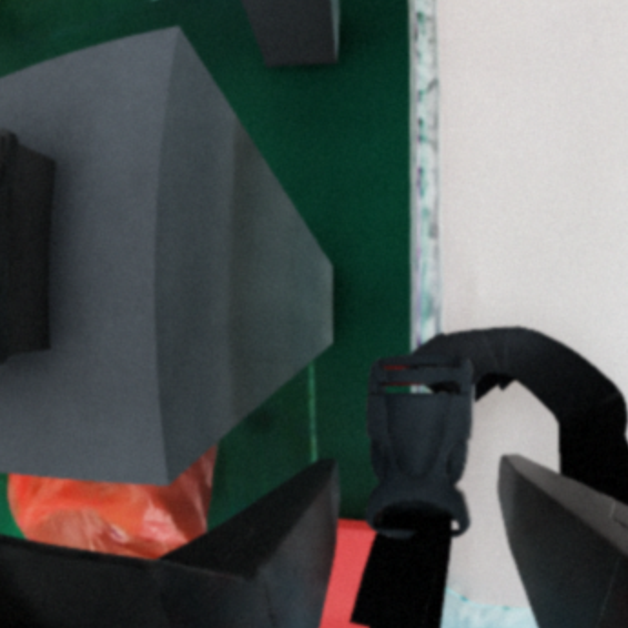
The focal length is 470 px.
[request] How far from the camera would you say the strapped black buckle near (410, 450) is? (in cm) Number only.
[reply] 10.2
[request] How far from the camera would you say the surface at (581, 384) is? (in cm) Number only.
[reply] 10.1
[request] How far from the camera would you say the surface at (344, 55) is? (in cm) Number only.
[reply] 86.4
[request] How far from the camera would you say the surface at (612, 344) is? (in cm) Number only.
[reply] 11.2
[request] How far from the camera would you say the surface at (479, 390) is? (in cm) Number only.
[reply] 10.9
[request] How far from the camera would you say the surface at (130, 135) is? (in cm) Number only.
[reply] 12.9
